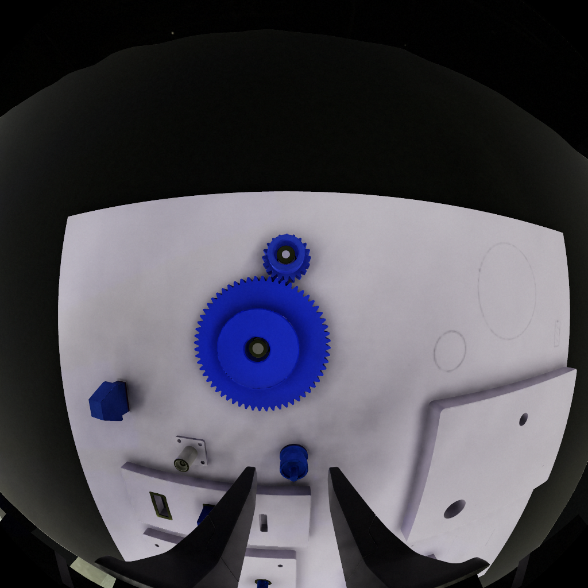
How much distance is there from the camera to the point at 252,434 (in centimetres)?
11.8

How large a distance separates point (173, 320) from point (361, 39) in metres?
0.789

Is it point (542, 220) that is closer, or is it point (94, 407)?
point (94, 407)

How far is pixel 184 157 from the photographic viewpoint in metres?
0.135

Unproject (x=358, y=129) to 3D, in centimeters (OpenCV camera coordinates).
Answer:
(4.1, -10.4, 13.7)

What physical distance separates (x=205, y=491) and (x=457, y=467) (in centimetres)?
14.4

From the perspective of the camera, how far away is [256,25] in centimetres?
38.6

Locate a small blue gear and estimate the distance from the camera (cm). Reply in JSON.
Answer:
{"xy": [293, 241], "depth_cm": 10.4}

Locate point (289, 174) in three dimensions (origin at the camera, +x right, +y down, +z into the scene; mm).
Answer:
(-3, -67, 134)

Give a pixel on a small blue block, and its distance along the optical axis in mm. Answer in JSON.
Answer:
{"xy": [108, 401], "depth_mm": 99}

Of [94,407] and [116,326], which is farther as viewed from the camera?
[116,326]

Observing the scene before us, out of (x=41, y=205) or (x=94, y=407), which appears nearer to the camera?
(x=94, y=407)

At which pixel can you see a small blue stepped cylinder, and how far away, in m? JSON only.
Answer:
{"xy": [291, 460], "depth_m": 0.103}

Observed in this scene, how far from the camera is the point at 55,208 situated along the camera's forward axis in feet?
0.436

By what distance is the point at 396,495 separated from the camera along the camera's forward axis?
116 mm

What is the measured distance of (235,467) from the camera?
0.117m

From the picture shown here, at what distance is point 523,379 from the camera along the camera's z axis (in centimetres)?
12.0

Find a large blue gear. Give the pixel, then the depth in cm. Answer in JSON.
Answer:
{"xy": [270, 302], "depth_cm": 11.2}

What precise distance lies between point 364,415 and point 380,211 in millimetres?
106

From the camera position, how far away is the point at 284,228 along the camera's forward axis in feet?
0.409

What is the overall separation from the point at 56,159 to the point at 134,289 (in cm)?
17.0
